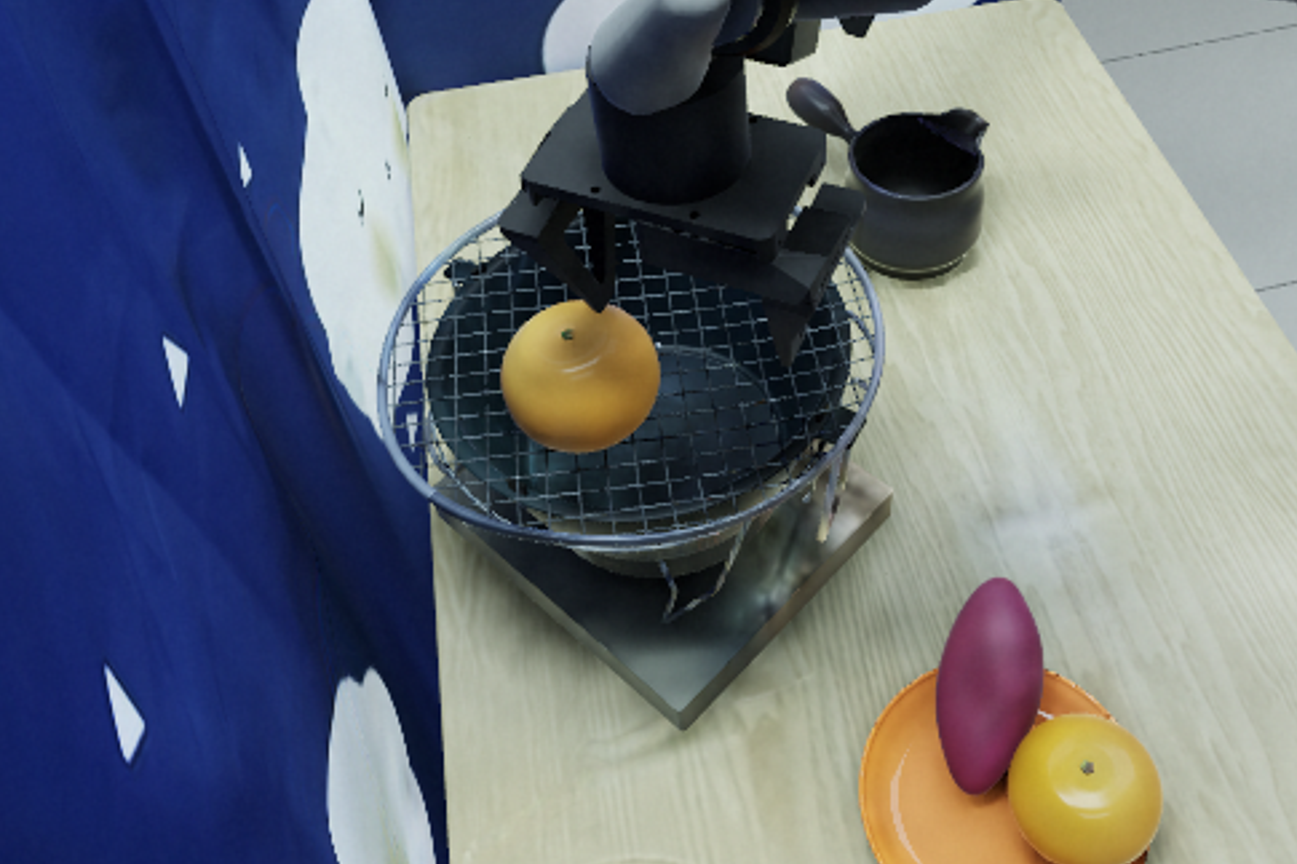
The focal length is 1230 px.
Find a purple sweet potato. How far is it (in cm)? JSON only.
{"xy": [990, 654], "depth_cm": 64.2}
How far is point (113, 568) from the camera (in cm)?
32.0
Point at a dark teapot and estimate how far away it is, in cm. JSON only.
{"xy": [913, 215], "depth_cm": 85.7}
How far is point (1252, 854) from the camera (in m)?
0.638
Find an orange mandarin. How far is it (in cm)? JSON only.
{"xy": [1087, 771], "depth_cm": 60.2}
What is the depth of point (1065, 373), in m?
0.852
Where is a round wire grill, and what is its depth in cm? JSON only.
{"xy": [798, 485], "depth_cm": 57.4}
